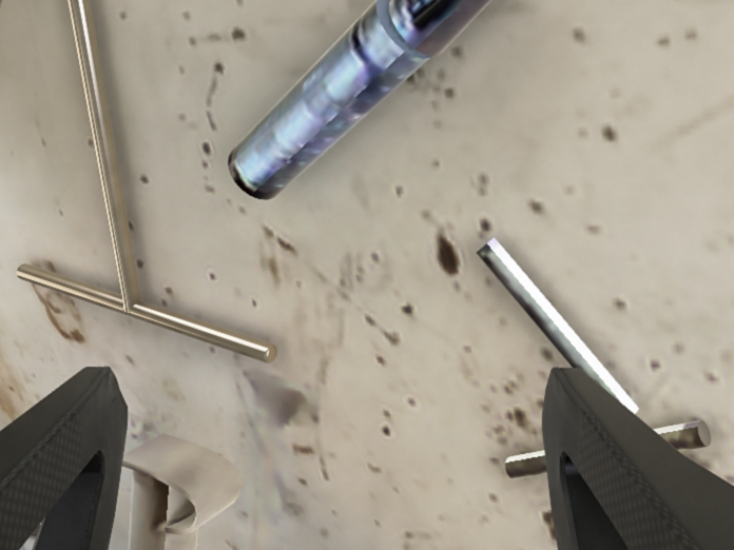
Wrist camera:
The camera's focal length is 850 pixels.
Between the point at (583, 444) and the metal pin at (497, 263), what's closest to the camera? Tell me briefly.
The point at (583, 444), by the look of it.
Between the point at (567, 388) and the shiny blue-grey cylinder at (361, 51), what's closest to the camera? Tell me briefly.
The point at (567, 388), by the look of it.
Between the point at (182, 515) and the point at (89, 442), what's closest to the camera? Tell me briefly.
The point at (89, 442), by the look of it.
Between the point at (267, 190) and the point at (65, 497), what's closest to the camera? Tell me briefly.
The point at (65, 497), by the look of it.
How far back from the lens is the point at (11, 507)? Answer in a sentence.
The camera is 10.0 centimetres from the point at (11, 507).
